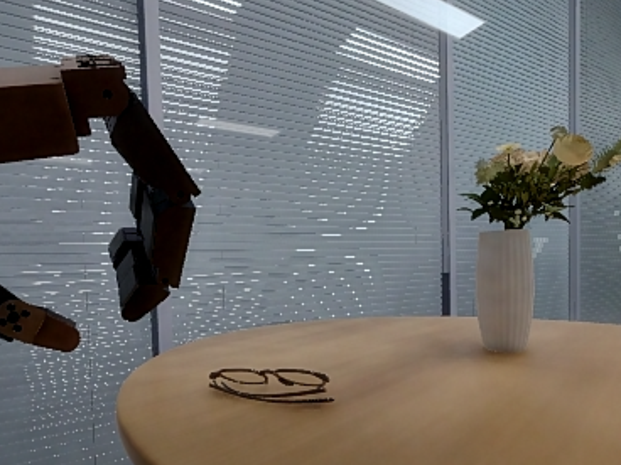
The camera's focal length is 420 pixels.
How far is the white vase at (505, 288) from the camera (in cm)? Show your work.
Actual span ≈ 18.5 cm
Edge pixels: (505, 230), (505, 351)
Span in pixels = 351 − 230 = 121 px
Distance from the camera = focal length × actual span ÷ span in pixels = 420 × 18.5 ÷ 121 = 64.2 cm
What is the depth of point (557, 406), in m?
0.405
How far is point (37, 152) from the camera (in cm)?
21.9
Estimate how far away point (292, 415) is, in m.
0.407
